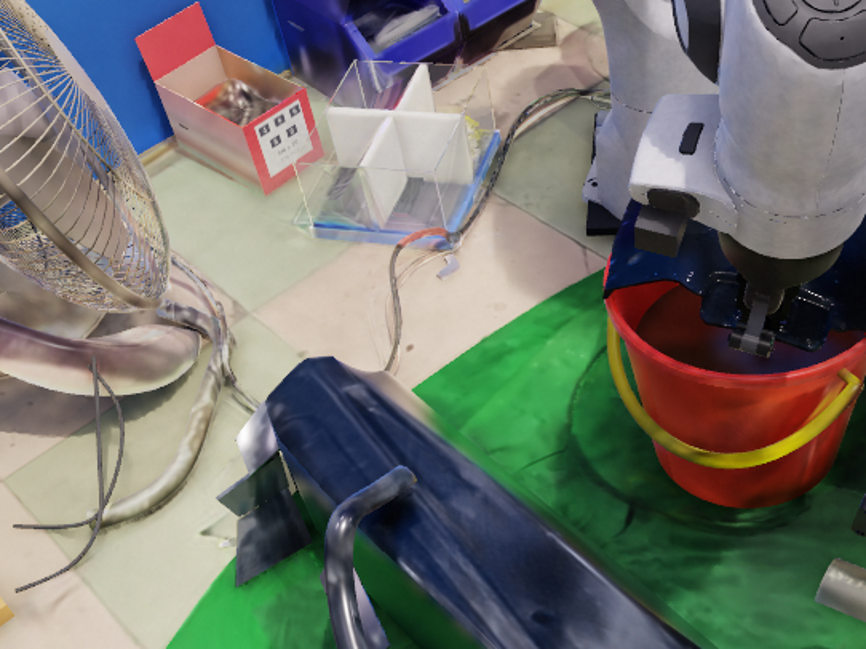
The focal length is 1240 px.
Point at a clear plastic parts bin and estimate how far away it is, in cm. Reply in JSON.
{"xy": [358, 168], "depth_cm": 126.8}
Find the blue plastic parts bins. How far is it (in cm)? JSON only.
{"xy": [441, 42], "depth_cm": 145.3}
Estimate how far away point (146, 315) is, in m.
1.310
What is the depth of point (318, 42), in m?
1.470
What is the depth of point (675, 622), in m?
0.922
